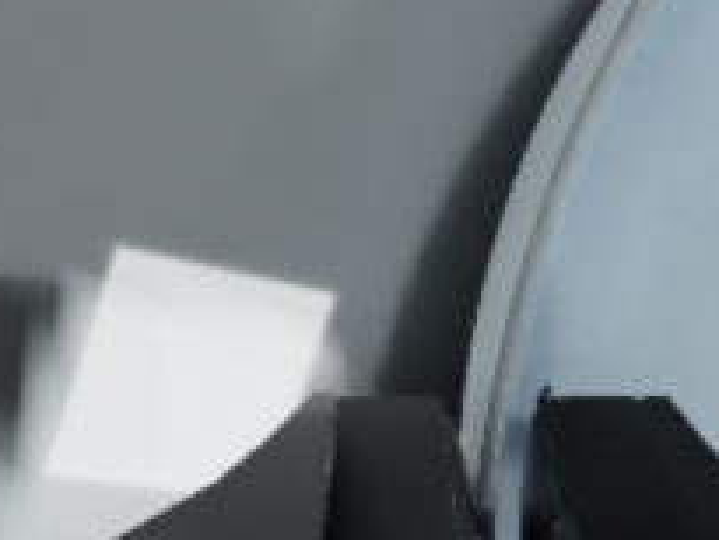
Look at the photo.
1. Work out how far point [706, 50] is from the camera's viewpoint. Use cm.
~11.8 cm
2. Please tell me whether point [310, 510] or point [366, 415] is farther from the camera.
point [366, 415]
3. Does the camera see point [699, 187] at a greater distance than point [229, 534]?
yes
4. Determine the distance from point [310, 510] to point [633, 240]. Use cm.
~6.2 cm
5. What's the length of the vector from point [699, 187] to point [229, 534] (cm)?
~7.6 cm
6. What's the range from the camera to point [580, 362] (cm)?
~12.1 cm
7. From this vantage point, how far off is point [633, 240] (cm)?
~12.0 cm
